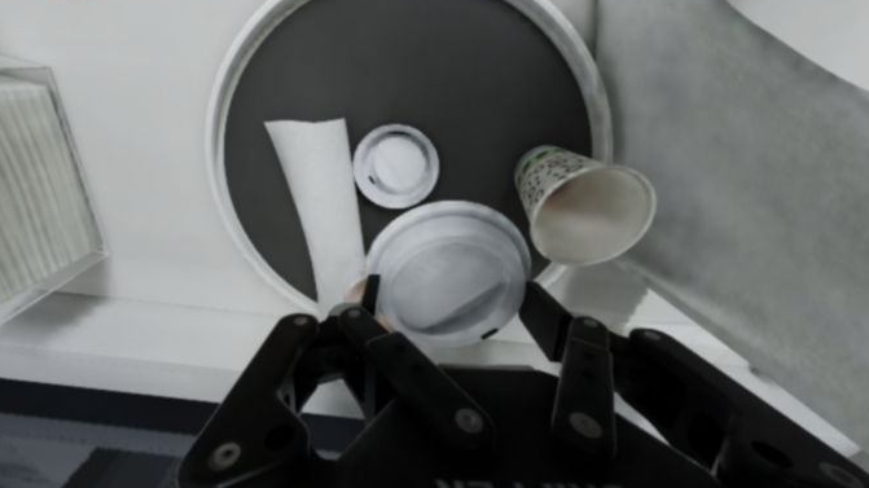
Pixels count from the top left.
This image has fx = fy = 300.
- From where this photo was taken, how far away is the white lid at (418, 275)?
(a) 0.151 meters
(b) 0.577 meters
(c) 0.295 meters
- (a) 0.151 meters
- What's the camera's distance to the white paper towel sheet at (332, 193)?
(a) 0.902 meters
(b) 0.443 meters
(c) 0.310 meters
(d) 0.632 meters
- (c) 0.310 meters
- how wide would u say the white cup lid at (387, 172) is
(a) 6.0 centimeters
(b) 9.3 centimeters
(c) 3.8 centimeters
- (b) 9.3 centimeters
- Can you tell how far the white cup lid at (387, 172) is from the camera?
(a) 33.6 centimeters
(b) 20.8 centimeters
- (a) 33.6 centimeters
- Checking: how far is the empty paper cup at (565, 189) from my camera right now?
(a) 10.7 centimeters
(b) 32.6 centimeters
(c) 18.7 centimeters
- (b) 32.6 centimeters
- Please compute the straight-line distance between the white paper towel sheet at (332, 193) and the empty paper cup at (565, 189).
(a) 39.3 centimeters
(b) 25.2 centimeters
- (b) 25.2 centimeters
